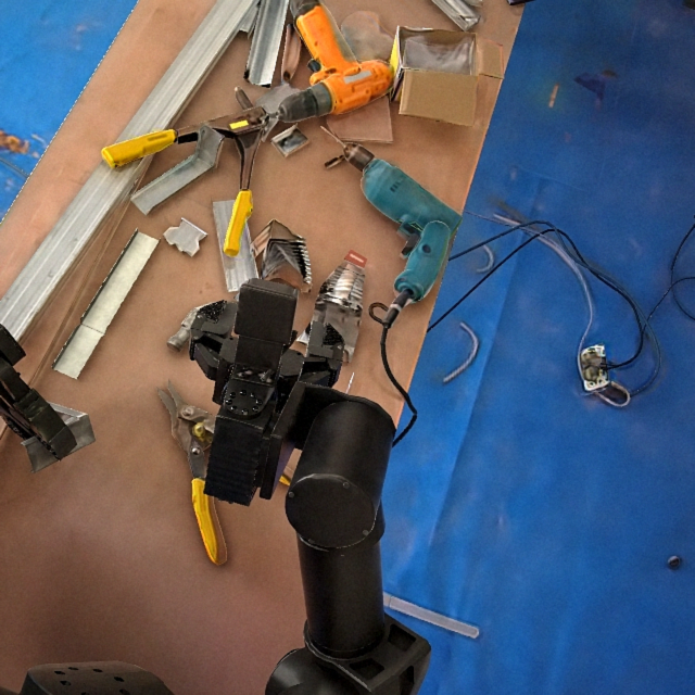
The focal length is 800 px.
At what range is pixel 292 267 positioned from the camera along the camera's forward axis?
43.49 inches

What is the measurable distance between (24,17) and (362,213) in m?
1.408

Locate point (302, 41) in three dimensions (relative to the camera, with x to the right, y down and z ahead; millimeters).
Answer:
(-75, -506, 1328)

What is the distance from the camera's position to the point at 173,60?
124.3 centimetres

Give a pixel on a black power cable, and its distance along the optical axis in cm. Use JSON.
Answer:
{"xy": [386, 366], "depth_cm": 108.0}

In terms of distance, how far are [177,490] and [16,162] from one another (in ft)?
4.147

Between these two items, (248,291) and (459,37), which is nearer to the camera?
(248,291)

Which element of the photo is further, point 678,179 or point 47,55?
point 678,179

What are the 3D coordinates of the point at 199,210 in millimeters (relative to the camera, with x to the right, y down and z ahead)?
(-216, -200, 1167)

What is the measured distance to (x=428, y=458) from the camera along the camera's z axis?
1.825 metres

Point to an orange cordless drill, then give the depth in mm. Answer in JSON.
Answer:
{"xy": [346, 88], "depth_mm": 1231}

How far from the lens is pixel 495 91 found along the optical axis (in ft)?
4.466

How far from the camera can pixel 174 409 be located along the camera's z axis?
1.030 m

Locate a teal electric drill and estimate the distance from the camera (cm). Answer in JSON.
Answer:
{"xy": [422, 267], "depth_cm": 112.6}

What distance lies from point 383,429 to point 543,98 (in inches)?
73.80

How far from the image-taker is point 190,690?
91.7 centimetres

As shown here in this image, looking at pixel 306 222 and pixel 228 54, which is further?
pixel 228 54

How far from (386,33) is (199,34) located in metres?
0.317

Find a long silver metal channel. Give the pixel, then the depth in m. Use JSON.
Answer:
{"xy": [85, 228], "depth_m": 1.080}

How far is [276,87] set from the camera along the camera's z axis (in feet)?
4.172

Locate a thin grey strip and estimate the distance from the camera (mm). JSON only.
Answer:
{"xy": [401, 608], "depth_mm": 1678}

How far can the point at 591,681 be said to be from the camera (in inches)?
66.68
